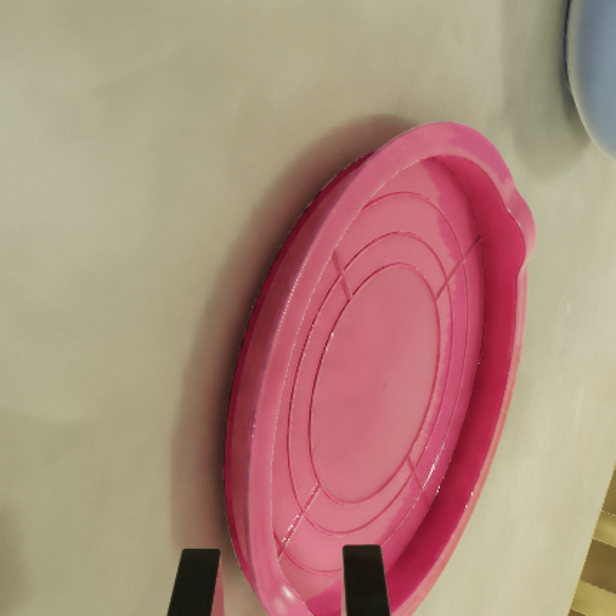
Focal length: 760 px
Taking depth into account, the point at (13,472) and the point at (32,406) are 13mm apart.
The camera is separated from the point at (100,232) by 152mm.
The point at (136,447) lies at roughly 171mm from the camera.
